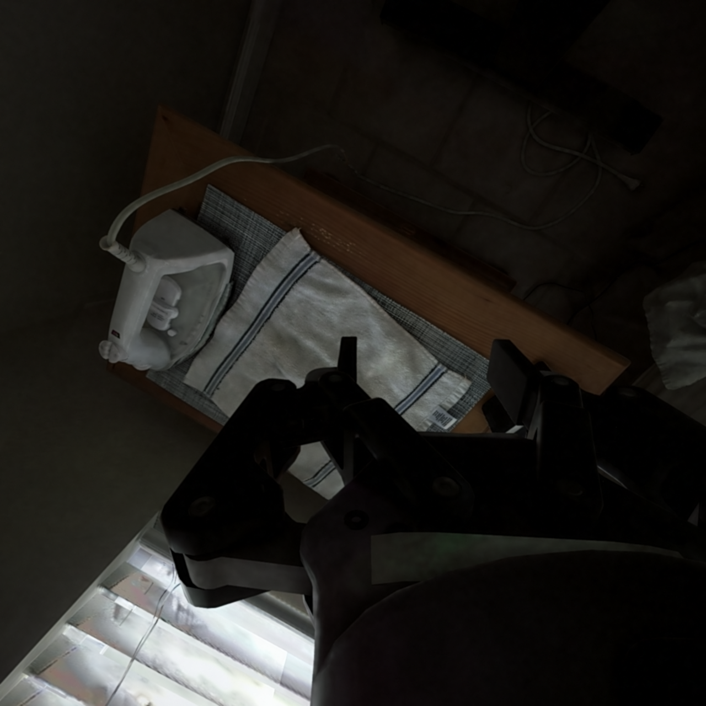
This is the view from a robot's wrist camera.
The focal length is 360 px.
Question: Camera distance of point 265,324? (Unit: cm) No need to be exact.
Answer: 50 centimetres

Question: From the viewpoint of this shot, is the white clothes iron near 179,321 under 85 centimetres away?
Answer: yes

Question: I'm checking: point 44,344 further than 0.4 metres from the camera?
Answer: yes

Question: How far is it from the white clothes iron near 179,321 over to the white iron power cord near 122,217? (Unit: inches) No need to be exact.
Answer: 7 inches

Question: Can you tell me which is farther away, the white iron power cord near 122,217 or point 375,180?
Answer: point 375,180

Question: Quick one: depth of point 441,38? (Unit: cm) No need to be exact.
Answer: 73 centimetres

